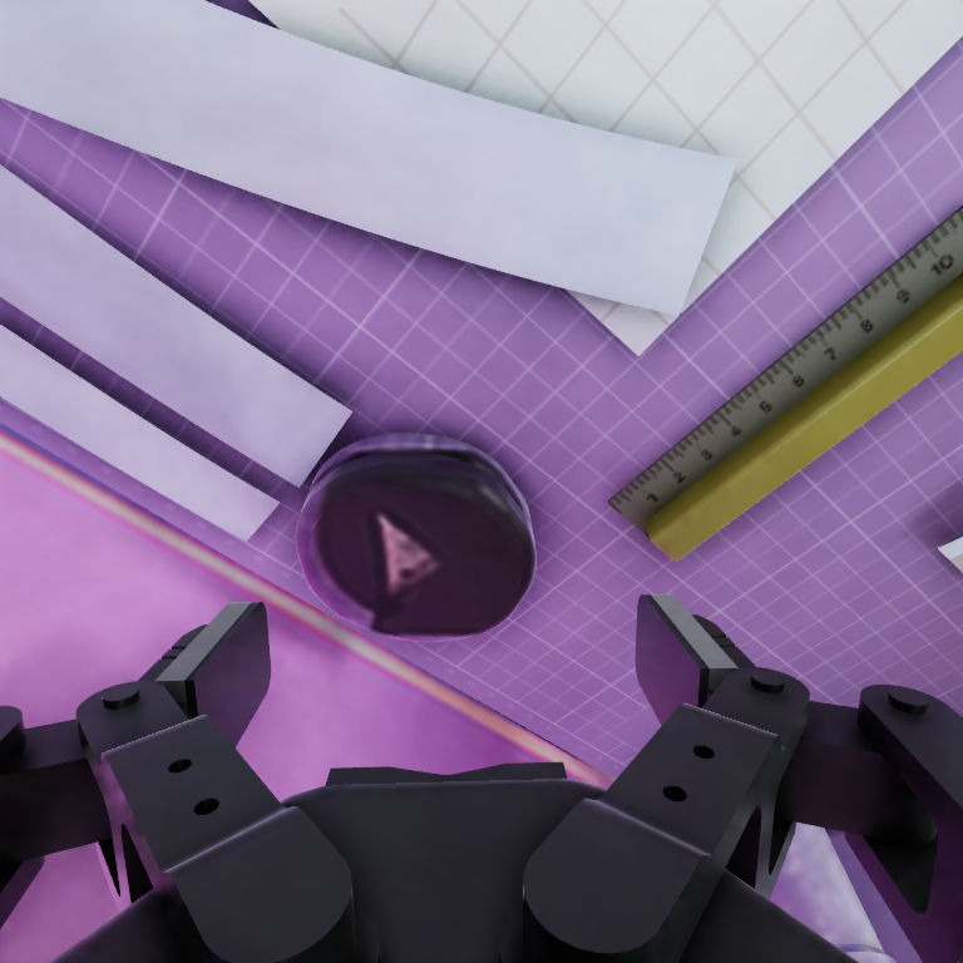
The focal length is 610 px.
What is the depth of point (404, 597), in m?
0.18
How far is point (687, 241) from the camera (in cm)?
12.6
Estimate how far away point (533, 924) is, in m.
0.05
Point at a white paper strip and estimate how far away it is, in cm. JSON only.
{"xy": [154, 345], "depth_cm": 15.3}
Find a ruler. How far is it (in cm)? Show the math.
Pixel: (897, 305)
Edges: (784, 353), (851, 433)
Size in pixels = sqrt((851 - 784)**2 + (433 - 353)**2) = 104 px
Real size ~ 2.8 cm
Depth = focal length * real size / size in pixels = 610 * 2.8 / 104 = 16.4 cm
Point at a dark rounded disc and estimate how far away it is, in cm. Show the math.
Pixel: (453, 531)
Edges: (294, 537), (533, 537)
Size in pixels = 533 - 294 = 239 px
Real size ~ 6.5 cm
Depth = focal length * real size / size in pixels = 610 * 6.5 / 239 = 16.6 cm
